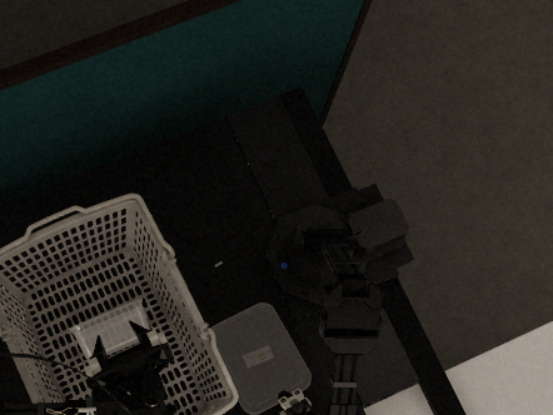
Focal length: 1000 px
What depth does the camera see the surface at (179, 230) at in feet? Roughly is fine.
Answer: 7 feet.
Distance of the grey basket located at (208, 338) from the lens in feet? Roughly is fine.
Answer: 6 feet.
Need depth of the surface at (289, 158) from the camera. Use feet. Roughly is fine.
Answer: 7 feet.
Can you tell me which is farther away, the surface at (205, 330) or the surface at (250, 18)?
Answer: The surface at (250, 18).
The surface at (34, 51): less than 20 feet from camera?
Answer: Yep.
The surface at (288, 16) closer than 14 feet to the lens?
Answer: Yep.
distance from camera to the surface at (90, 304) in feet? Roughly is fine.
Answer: 7 feet.
